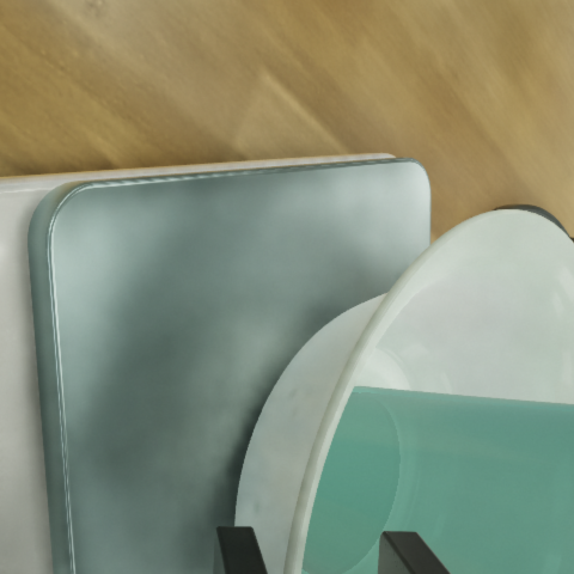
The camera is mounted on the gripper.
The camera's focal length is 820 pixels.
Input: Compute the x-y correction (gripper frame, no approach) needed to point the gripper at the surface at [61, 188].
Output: Shift 5.0 cm left and 7.5 cm up.
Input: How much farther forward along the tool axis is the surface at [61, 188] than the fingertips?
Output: About 2.5 cm along the axis.
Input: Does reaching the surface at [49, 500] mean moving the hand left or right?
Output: Looks like left.
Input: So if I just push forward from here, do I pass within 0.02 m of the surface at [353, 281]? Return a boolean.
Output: False
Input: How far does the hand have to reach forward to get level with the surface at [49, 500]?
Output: I'd say 2.7 cm.
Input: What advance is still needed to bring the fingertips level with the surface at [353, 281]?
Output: Roughly 8.6 cm ahead of the tips.
